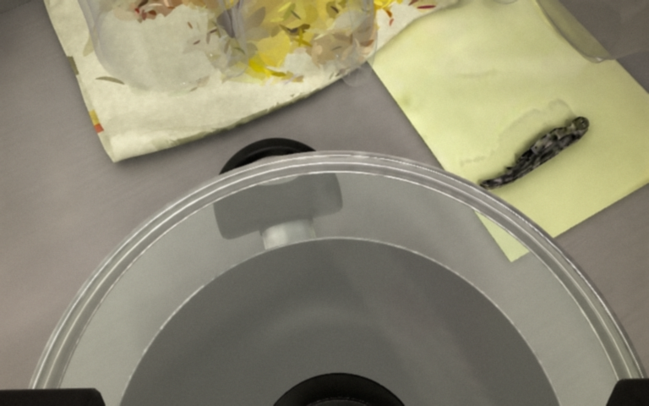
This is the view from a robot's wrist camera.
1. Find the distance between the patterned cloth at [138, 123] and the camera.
42.1 cm
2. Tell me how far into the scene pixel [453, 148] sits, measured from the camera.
42.6 cm
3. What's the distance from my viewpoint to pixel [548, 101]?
44.4 cm
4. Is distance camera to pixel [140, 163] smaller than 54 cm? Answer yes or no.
yes
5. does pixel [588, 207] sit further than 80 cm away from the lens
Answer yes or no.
no
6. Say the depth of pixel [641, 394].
4.5 cm
